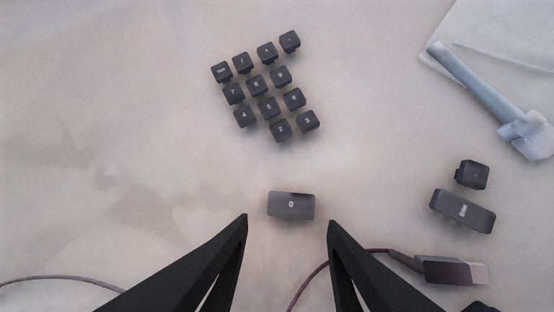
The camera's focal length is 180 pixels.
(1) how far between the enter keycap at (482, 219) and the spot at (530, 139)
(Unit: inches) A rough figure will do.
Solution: 3
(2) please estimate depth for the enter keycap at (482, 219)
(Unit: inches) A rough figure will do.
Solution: 5
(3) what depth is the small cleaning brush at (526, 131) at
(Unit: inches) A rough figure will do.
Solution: 5
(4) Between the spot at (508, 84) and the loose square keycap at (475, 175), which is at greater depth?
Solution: spot at (508, 84)
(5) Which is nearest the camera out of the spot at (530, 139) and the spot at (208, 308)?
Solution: spot at (208, 308)
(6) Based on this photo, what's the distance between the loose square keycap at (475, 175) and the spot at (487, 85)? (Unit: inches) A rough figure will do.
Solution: 3
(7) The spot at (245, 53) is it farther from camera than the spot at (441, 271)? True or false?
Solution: true
